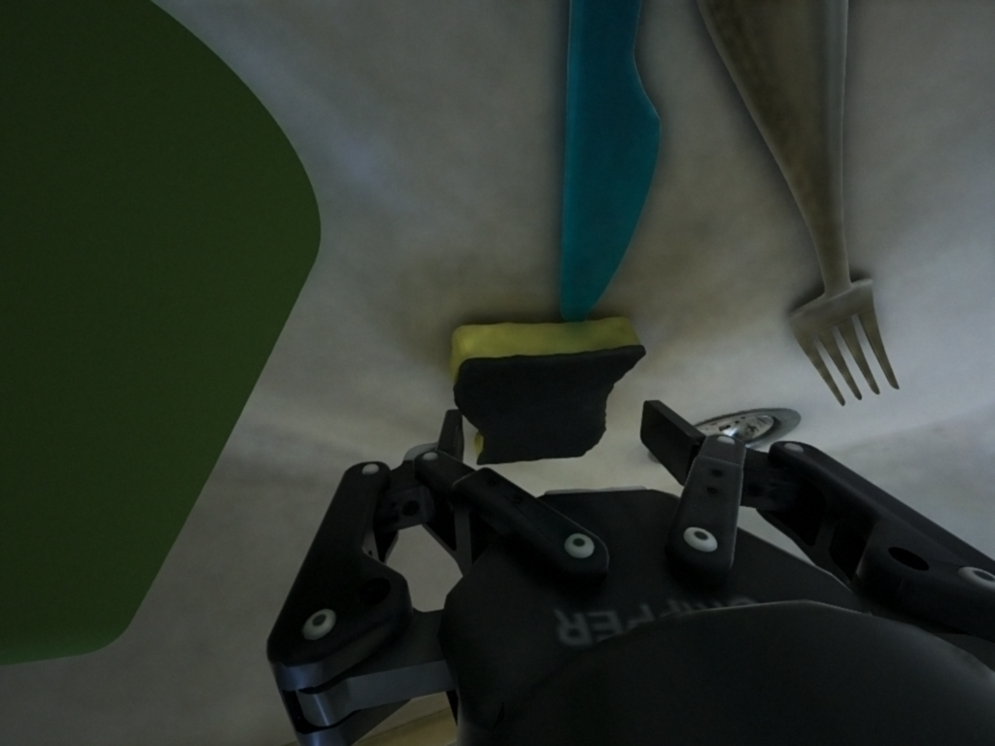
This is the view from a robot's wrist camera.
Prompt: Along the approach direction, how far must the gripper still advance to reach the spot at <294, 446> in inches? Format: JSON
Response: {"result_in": 0.9}

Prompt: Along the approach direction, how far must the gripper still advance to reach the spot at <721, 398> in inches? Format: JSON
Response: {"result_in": 1.4}

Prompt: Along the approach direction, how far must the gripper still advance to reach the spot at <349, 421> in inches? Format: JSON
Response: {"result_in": 0.7}

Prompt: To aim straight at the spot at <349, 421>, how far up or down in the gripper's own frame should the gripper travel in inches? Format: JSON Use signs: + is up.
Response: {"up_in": -0.4}

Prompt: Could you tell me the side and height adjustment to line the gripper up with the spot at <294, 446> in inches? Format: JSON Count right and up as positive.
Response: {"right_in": -5.6, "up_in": -1.1}

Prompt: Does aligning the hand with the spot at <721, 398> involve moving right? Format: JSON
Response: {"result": true}

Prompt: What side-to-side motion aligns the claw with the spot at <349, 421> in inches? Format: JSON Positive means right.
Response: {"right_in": -4.2}

